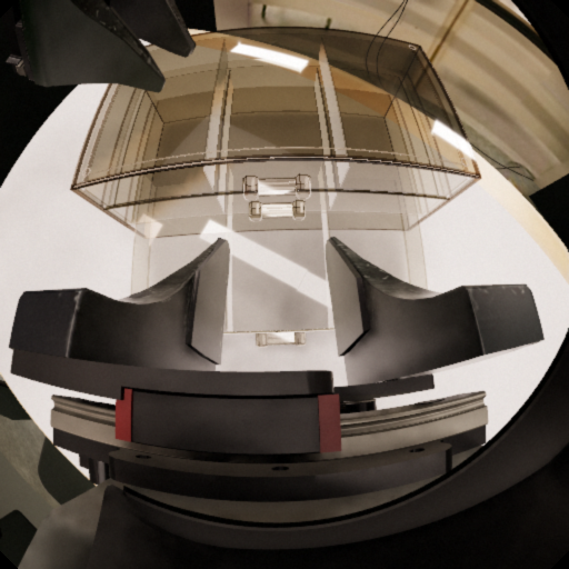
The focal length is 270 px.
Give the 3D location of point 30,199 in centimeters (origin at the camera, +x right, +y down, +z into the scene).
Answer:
(-32.4, -10.8, 22.0)

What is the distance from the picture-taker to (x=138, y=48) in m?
0.082

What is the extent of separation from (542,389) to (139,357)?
0.219 feet

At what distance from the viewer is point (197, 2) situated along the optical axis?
532mm

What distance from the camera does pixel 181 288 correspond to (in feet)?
0.277

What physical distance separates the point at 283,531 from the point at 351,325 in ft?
0.312

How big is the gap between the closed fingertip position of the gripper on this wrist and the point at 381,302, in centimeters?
8.1

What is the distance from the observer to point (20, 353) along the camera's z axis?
0.100 ft

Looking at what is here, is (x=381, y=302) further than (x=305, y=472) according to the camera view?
Yes

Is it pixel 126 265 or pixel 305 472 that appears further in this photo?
pixel 126 265

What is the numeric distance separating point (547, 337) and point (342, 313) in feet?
1.034

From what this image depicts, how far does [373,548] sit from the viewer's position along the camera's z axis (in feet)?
0.039

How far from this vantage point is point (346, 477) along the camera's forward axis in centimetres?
2.6

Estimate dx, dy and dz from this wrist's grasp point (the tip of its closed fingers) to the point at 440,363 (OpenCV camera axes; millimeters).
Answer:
(35, 42, -97)

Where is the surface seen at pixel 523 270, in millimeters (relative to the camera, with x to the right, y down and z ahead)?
(275, -16, 221)

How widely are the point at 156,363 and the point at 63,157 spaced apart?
1.128 ft

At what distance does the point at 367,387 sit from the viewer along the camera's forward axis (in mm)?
78

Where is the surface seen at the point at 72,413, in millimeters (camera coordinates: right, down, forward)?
(-38, 23, 34)

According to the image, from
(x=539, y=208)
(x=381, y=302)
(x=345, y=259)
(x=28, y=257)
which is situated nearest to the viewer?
(x=381, y=302)

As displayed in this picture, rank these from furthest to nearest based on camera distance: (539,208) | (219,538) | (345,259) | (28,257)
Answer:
(539,208)
(28,257)
(345,259)
(219,538)

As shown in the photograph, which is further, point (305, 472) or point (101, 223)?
point (101, 223)

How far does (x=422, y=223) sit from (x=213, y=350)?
212mm

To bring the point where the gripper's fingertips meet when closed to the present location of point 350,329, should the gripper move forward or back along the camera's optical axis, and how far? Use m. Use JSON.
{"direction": "back", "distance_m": 0.038}

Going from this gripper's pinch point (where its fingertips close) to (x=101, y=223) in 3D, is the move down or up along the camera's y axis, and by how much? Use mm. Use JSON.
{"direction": "up", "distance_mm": 33}

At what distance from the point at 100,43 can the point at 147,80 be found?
39mm

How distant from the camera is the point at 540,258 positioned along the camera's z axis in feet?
0.736

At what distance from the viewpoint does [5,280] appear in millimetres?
206
